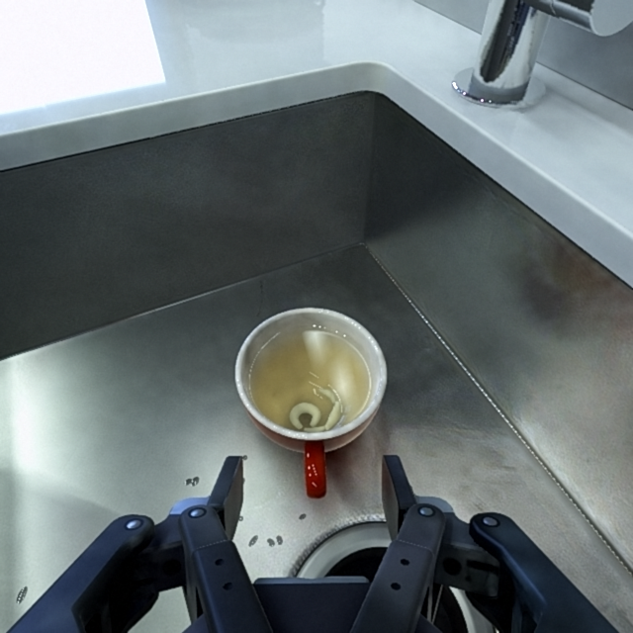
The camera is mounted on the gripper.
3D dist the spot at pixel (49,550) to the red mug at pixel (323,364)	19.8 centimetres.
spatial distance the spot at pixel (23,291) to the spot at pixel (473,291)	31.4 centimetres.
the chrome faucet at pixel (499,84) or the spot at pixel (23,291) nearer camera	The chrome faucet at pixel (499,84).
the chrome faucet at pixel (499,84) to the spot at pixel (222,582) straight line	28.1 centimetres.
